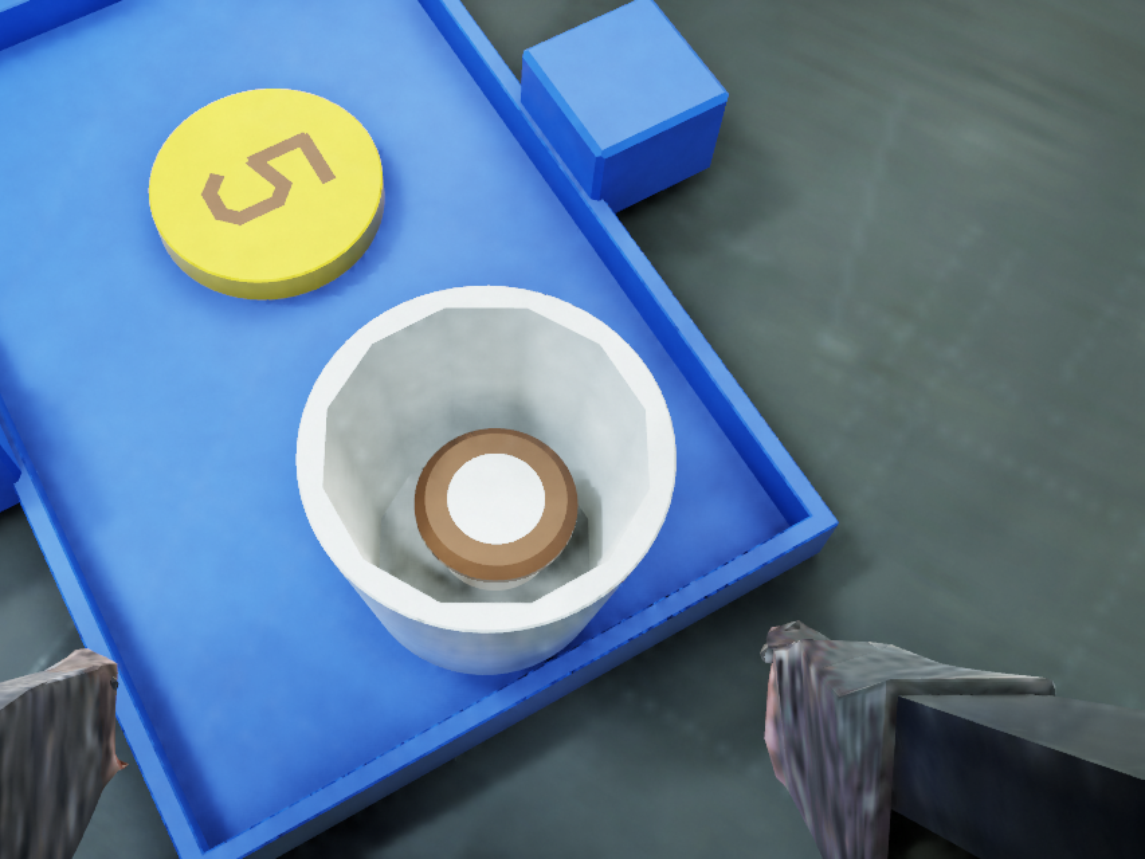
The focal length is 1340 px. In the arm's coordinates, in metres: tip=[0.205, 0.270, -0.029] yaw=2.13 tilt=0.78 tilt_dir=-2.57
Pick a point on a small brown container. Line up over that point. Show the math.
Small brown container: at (475, 516)
Going straight down, the gripper lands at: (451, 778)
Error right in the image ≈ 0.003 m
Error up in the image ≈ 0.030 m
Image right, in the arm's axes = (cos(yaw), sin(yaw)) = (cos(2.13), sin(2.13)) = (-0.531, 0.848)
Image up, in the arm's axes = (-sin(yaw), cos(yaw)) = (-0.848, -0.531)
Move = error right × image right + error up × image up = 0.003 × (-0.531, 0.848) + 0.030 × (-0.848, -0.531) = (-0.027, -0.013) m
Goal = tip + move = (0.205, 0.270) + (-0.027, -0.013) = (0.178, 0.257) m
Length of the move = √((-0.027)² + (-0.013)²) = 0.030 m
Lined up before moving (within 0.02 m)? 0.030 ≥ 0.02, so no
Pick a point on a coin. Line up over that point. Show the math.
Coin: at (257, 153)
Going straight down, the gripper lands at: (451, 778)
Error right in the image ≈ -0.032 m
Error up in the image ≈ 0.099 m
Image right, in the arm's axes = (cos(yaw), sin(yaw)) = (cos(2.13), sin(2.13)) = (-0.531, 0.848)
Image up, in the arm's axes = (-sin(yaw), cos(yaw)) = (-0.848, -0.531)
Move = error right × image right + error up × image up = -0.032 × (-0.531, 0.848) + 0.099 × (-0.848, -0.531) = (-0.067, -0.080) m
Goal = tip + move = (0.205, 0.270) + (-0.067, -0.080) = (0.138, 0.190) m
Length of the move = √((-0.067)² + (-0.080)²) = 0.104 m
Lined up before moving (within 0.02 m)? 0.104 ≥ 0.02, so no
